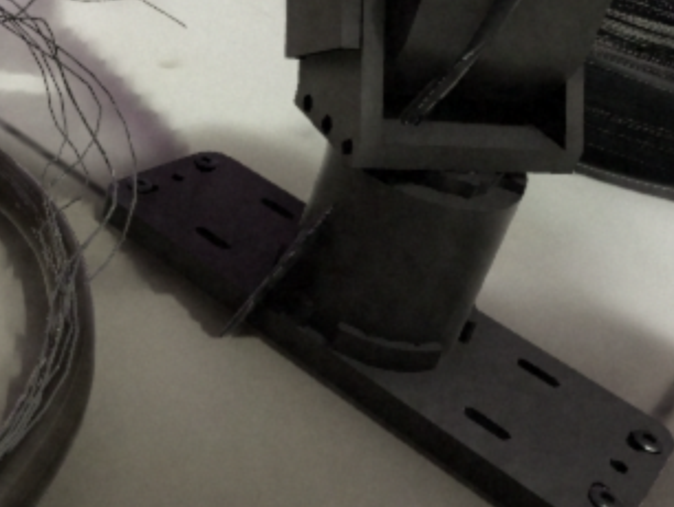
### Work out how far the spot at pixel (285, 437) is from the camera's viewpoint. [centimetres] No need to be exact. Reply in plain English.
The camera sees the spot at pixel (285, 437) at a depth of 30 cm.

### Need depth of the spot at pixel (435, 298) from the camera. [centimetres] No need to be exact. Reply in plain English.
The depth of the spot at pixel (435, 298) is 31 cm.

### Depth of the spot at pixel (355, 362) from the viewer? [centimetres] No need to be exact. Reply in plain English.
The picture puts the spot at pixel (355, 362) at a depth of 32 cm.

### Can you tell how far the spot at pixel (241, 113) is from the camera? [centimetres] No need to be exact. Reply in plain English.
Measured from the camera, the spot at pixel (241, 113) is 47 cm away.

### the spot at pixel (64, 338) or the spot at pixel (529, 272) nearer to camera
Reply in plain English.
Checking the spot at pixel (64, 338) against the spot at pixel (529, 272), the one with less depth is the spot at pixel (64, 338).

